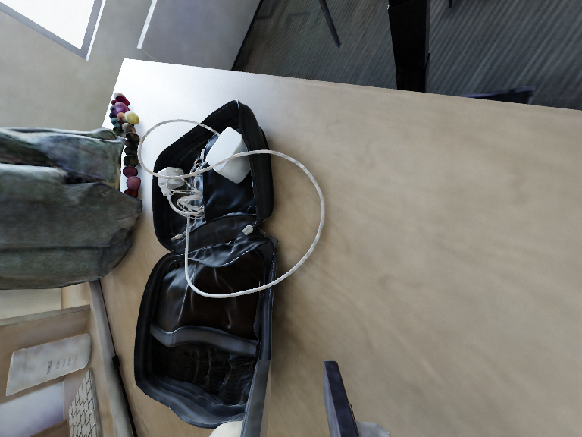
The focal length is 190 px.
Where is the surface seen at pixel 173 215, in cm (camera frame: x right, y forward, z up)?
(-18.9, 30.4, 0.5)

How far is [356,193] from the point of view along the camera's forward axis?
0.153 m

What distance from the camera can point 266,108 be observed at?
227 millimetres

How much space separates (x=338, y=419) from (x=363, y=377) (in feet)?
0.262

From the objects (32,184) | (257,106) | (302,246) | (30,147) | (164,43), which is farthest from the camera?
(164,43)

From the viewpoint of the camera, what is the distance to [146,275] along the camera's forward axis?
0.341m

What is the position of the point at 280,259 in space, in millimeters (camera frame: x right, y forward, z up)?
(-10, 185, -41)

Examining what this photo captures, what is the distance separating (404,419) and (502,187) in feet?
0.498

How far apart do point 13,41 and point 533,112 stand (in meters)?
1.875

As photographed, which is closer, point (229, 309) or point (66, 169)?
point (229, 309)

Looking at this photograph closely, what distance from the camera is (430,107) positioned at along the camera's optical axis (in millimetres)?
133

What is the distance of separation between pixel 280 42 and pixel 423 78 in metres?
1.224

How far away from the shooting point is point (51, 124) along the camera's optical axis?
1116 mm

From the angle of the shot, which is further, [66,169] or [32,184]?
[66,169]

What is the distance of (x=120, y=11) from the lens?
3.561 ft

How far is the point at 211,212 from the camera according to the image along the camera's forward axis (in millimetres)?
230

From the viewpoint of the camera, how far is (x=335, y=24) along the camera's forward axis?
1.104 m
